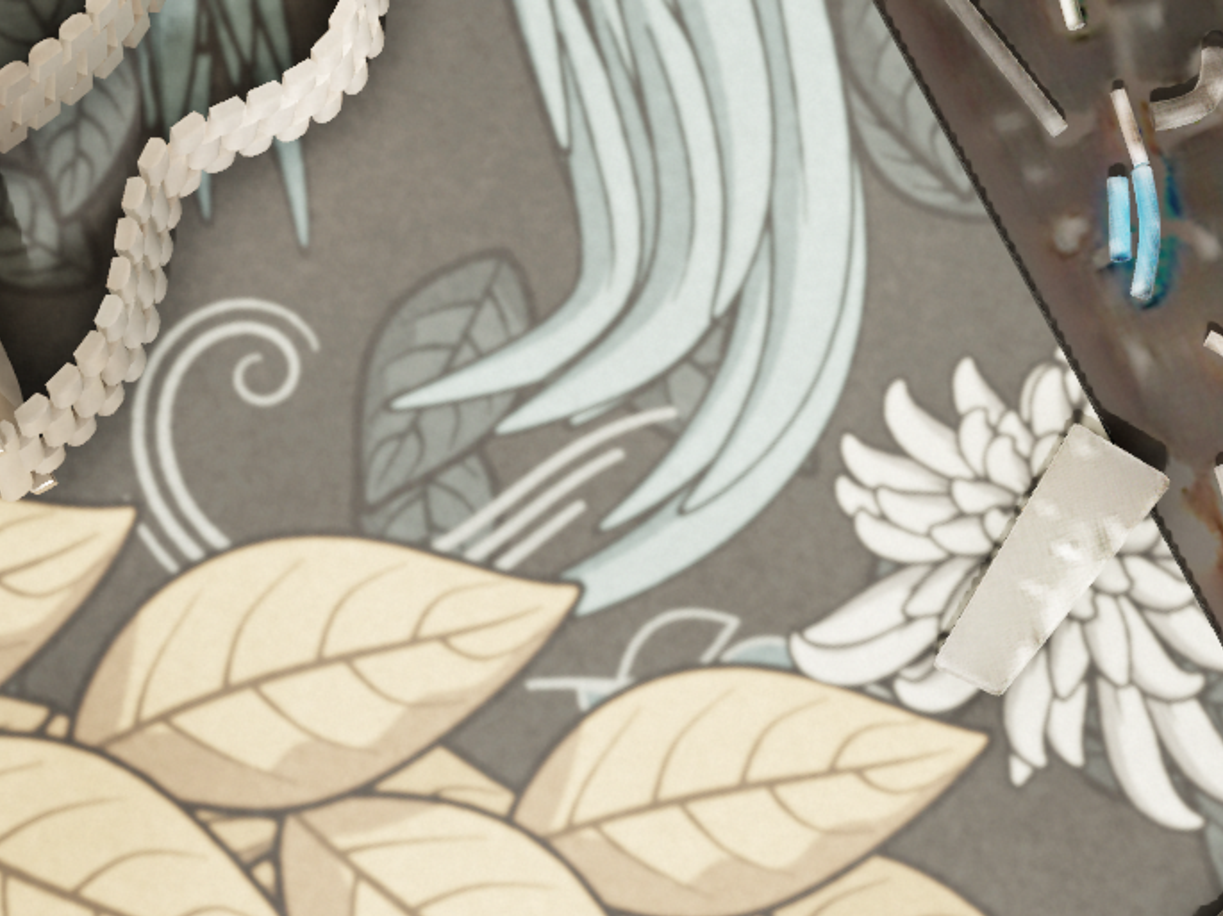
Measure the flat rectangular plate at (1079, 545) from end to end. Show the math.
Actual size ≈ 3.2 cm
Edge pixels: (982, 688), (1123, 449)
Size in pixels = √((1123 - 982)² + (688 - 449)²) = 277 px
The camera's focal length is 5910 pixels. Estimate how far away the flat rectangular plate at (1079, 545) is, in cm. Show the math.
Depth = focal length × actual size / size in pixels = 5910 × 3.2 / 277 = 68.3 cm
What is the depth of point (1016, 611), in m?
0.652
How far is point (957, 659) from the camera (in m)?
0.650
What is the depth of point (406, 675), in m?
0.648
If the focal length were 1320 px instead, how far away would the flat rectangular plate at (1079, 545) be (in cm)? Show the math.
Depth = focal length × actual size / size in pixels = 1320 × 3.2 / 277 = 15.2 cm
